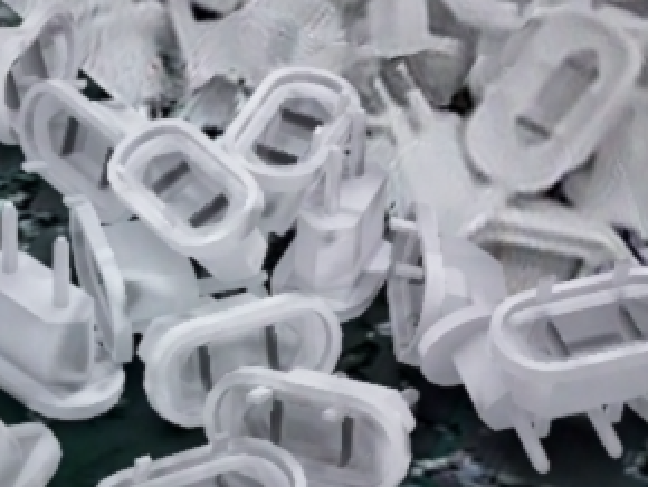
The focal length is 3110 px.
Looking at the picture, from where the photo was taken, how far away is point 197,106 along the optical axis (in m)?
0.774

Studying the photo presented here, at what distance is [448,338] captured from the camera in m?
0.689

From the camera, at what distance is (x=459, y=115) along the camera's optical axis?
72.5 centimetres

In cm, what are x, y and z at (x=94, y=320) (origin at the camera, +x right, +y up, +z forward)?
(-5.3, -1.8, 71.4)

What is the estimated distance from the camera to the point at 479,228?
2.368 feet

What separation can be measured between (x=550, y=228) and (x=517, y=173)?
0.015 metres

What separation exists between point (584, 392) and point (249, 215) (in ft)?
0.272

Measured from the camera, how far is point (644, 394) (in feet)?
2.240

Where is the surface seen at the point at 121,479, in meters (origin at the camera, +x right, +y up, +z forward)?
(-0.041, -0.048, 0.631)

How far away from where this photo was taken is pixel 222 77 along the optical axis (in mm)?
767

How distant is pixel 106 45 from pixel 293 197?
0.334 ft

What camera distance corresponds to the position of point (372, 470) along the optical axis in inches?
26.01

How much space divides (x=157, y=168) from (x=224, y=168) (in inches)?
0.85

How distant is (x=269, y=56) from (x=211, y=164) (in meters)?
0.072

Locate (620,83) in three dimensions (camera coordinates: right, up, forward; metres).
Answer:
(0.068, 0.037, 0.720)

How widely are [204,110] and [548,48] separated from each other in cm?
9.4

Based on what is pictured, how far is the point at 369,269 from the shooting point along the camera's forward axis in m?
0.732

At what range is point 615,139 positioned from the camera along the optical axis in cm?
71.6
